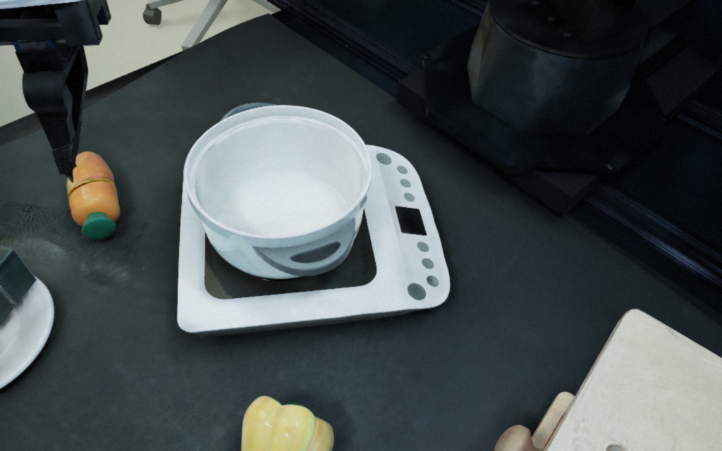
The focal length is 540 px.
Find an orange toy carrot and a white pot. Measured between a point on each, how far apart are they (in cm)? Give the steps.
Orange toy carrot: pixel (87, 205), depth ≈ 39.3 cm
White pot: pixel (266, 186), depth ≈ 40.3 cm
Gap in the image plane ≈ 12.8 cm
Depth gap = 40.3 − 39.3 = 1.0 cm
Straight-line distance = √(gap in the image plane² + depth gap²) = √(12.8² + 1.0²) = 12.8 cm
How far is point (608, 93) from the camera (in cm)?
41.8
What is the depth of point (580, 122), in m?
0.43
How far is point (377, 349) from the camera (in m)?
0.36
